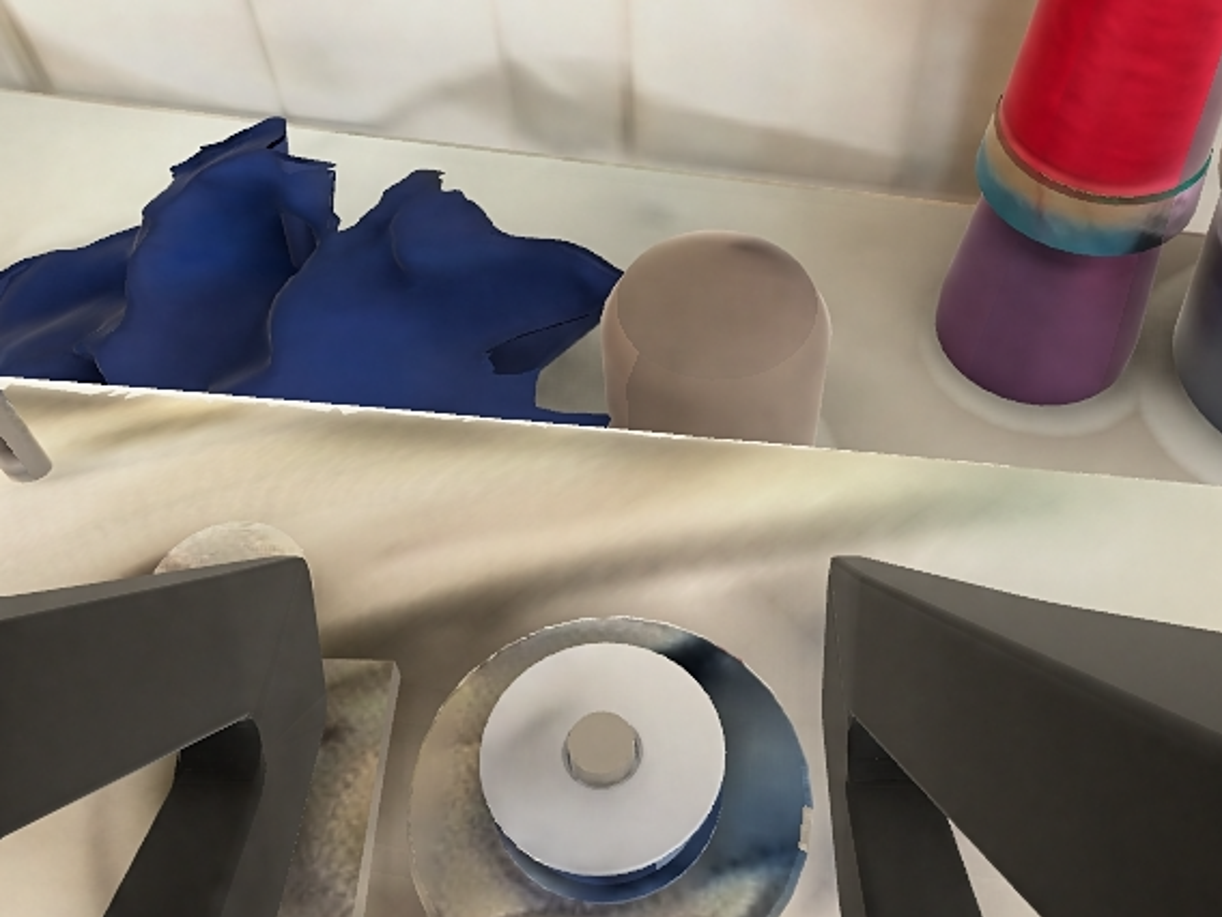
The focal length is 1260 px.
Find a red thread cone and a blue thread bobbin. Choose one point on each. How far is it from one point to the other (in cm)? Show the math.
Red thread cone: pixel (1115, 151), depth ≈ 33.6 cm
Blue thread bobbin: pixel (633, 862), depth ≈ 10.2 cm
Difference across the image ≈ 17.3 cm
Depth difference = 33.6 − 10.2 = 23.4 cm
Distance = √(difference across the image² + depth difference²) = √(17.3² + 23.4²) = 29.1 cm
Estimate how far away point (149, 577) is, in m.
0.076
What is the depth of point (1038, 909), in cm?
4.6
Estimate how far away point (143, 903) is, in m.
0.079
